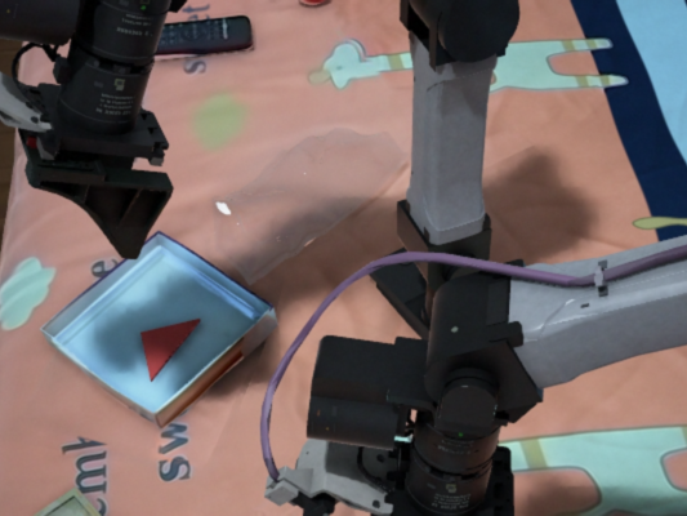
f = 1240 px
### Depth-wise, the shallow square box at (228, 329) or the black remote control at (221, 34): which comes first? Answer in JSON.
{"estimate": "shallow square box"}

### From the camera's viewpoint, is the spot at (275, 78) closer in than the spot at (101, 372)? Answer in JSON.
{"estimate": false}

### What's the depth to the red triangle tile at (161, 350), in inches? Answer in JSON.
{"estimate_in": 48}

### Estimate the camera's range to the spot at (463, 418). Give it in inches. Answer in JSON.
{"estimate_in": 29}

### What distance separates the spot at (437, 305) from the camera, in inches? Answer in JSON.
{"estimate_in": 31}

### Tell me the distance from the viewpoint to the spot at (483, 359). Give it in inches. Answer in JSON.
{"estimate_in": 29}

